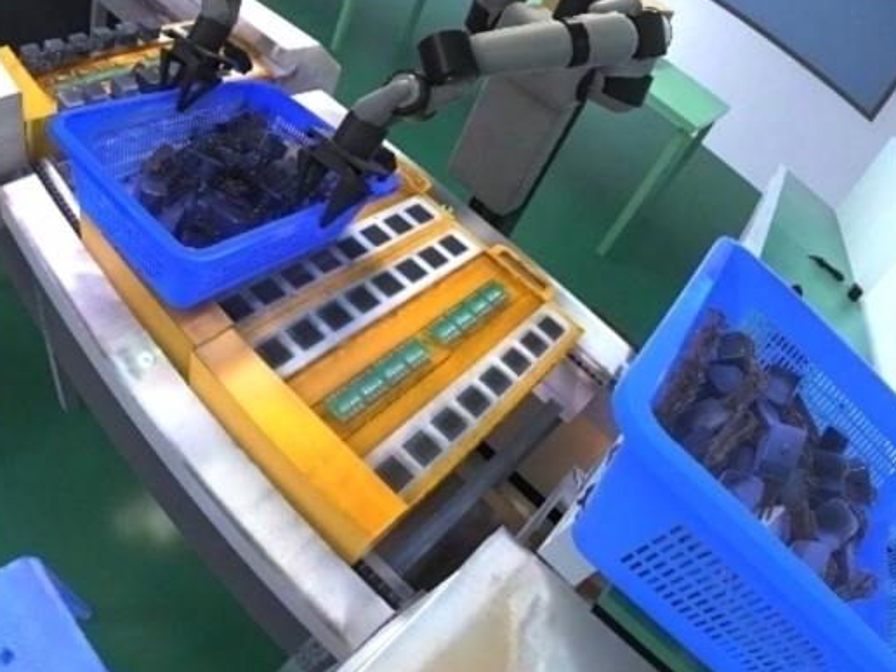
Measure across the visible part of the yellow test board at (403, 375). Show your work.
Physical size ~ 30.4 cm
Edges: (323, 291), (473, 449)
Size in the image = sqrt((473 - 323)**2 + (449 - 291)**2) = 218 px
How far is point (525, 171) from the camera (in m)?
1.161
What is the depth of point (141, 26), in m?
1.156
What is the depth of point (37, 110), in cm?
86.0
